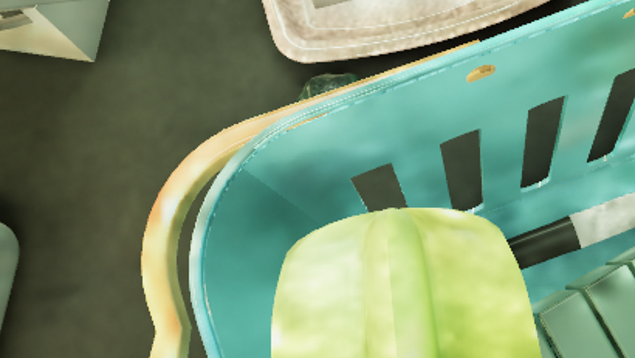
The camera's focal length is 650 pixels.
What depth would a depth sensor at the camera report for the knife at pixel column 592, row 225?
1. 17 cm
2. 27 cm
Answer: 2. 27 cm
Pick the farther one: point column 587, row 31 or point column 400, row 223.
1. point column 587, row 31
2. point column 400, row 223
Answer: 1. point column 587, row 31
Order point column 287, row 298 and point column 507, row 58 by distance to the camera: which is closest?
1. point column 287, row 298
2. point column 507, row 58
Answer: 1. point column 287, row 298
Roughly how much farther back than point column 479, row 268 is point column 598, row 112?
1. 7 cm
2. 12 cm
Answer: 2. 12 cm
